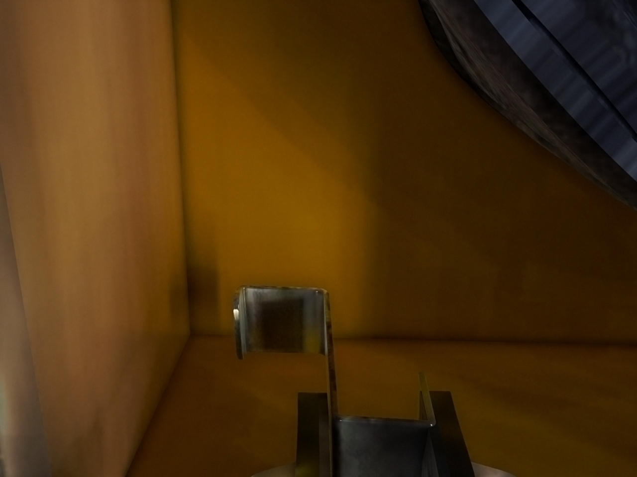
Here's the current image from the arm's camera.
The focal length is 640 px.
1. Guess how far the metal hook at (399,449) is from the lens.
It's roughly 14.4 cm from the lens.
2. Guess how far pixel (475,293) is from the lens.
The depth is 23.7 cm.
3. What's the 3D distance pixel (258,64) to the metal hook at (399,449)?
That's roughly 12.9 cm.
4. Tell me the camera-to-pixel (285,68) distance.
20.9 cm.
